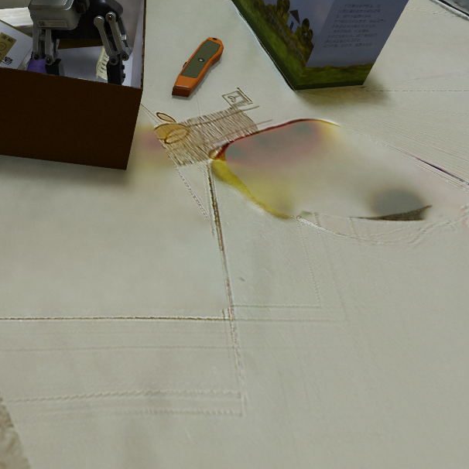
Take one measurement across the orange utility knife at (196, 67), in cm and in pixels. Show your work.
Physical size ≈ 3.2 cm
Opposite edges: (188, 60), (205, 75)
Size in the image = sqrt((205 - 188)^2 + (75 - 60)^2) = 23 px
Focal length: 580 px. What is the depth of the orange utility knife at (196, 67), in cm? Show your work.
Depth = focal length * physical size / size in the image = 580 * 3.2 / 23 = 80.7 cm
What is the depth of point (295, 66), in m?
0.824
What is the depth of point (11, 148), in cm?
61.6
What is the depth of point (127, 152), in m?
0.630
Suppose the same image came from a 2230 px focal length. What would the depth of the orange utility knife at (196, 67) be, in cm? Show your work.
Depth = focal length * physical size / size in the image = 2230 * 3.2 / 23 = 310.3 cm
